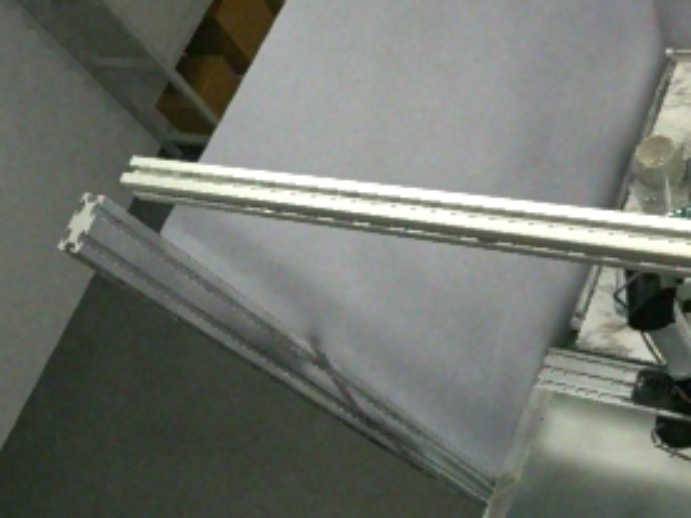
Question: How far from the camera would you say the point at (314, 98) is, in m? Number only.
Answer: 1.09

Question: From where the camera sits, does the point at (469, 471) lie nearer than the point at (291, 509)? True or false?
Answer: true

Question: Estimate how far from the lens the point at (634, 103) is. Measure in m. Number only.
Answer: 1.88

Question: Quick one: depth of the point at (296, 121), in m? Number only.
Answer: 1.07

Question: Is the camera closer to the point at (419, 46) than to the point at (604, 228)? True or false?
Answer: false

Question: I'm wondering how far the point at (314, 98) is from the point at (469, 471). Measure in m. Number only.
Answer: 0.74

